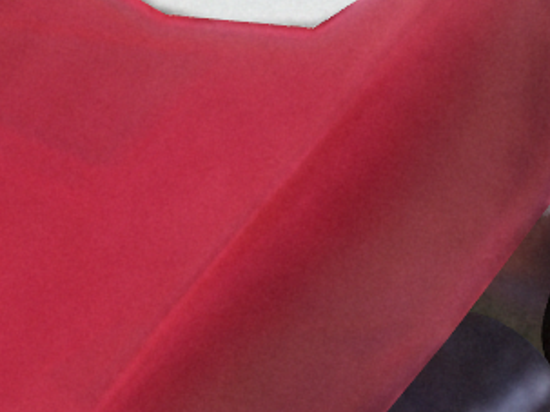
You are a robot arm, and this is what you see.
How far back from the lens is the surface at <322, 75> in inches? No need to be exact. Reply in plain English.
About 12 inches.
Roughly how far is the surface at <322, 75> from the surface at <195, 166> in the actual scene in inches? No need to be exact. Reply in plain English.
Approximately 2 inches.
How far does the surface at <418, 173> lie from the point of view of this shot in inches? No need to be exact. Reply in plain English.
Its depth is about 13 inches.
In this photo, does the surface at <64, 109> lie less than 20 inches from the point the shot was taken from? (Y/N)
Y
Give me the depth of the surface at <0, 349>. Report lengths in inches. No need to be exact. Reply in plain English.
Close to 12 inches.
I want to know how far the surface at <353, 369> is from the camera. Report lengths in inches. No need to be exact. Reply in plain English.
I'd say 14 inches.
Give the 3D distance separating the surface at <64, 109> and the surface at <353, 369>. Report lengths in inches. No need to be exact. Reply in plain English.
Roughly 5 inches in a straight line.
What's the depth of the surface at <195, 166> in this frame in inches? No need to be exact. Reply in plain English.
The camera is 12 inches from the surface at <195, 166>.
